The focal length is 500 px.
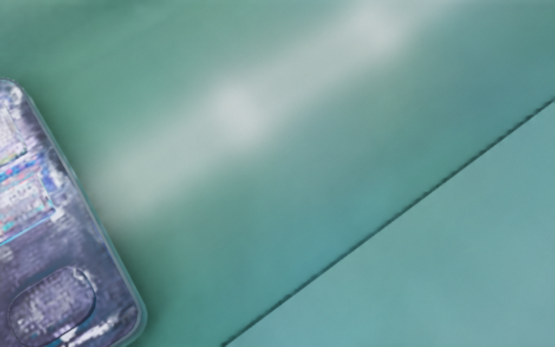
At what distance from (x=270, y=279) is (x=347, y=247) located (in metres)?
0.029

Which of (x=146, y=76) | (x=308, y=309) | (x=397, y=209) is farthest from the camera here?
(x=146, y=76)

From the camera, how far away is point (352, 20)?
0.703 ft

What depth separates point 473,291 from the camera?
15.8 centimetres

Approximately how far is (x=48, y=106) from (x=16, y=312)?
0.084 m

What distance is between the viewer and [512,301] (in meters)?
0.156

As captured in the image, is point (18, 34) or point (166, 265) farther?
point (18, 34)

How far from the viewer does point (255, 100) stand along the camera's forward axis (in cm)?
20.0

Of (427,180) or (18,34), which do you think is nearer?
(427,180)

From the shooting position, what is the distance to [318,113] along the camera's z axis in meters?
0.196

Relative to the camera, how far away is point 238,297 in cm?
16.9

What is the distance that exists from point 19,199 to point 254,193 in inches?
3.17

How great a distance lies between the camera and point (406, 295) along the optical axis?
0.158 meters

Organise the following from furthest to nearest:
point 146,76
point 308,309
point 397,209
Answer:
point 146,76
point 397,209
point 308,309

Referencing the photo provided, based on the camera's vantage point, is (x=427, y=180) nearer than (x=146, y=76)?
Yes

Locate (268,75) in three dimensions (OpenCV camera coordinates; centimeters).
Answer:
(-0.4, -4.0, 20.4)

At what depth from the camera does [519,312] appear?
155 mm

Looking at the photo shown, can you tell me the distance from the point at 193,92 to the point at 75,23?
6.5cm

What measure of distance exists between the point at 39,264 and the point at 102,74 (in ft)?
0.272

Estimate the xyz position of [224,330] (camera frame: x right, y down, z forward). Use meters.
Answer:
(-0.018, 0.052, 0.165)

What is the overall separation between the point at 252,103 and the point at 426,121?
68 mm

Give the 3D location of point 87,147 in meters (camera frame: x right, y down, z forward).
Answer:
(-0.073, -0.010, 0.193)

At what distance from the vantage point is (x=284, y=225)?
0.585ft
